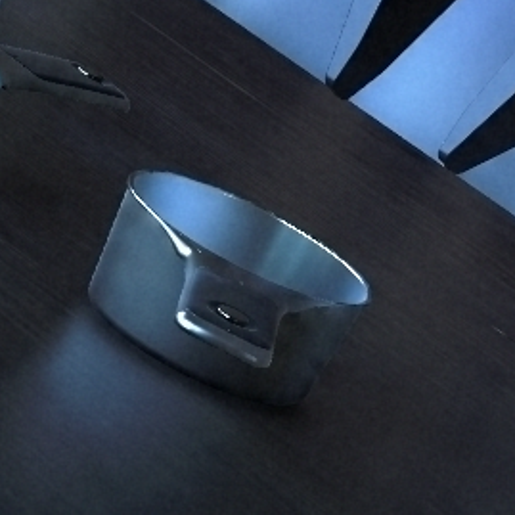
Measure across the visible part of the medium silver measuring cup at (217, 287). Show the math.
True size ≈ 6.8 cm
Opposite edges: (109, 234), (336, 347)
Size in pixels = √((336 - 109)² + (347 - 234)²) = 254 px
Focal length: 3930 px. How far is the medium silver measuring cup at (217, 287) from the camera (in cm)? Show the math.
Distance = focal length × true size / size in pixels = 3930 × 6.8 / 254 = 105.2 cm
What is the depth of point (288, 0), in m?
1.568
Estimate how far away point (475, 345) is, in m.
1.225
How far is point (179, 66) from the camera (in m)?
1.399
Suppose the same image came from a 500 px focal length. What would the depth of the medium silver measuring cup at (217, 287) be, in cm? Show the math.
Distance = focal length × true size / size in pixels = 500 × 6.8 / 254 = 13.4 cm
